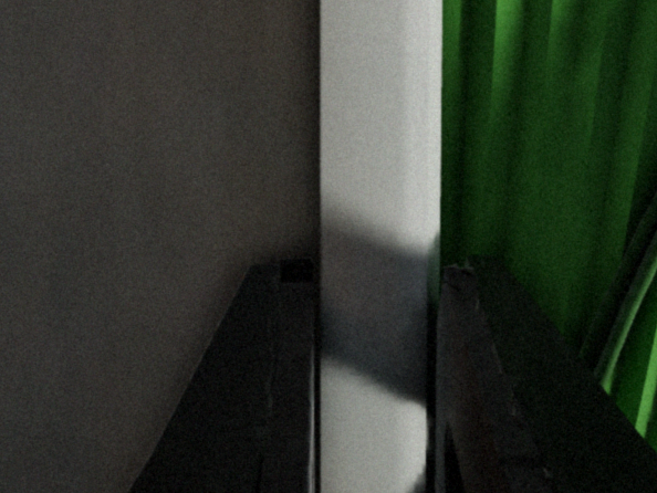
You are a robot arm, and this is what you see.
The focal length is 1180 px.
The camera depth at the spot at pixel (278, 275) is 94 mm.
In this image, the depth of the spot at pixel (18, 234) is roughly 114 mm.
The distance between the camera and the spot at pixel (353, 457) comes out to 92 mm.
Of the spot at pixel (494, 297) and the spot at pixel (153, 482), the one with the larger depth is the spot at pixel (494, 297).
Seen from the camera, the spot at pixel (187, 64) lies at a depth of 106 mm.
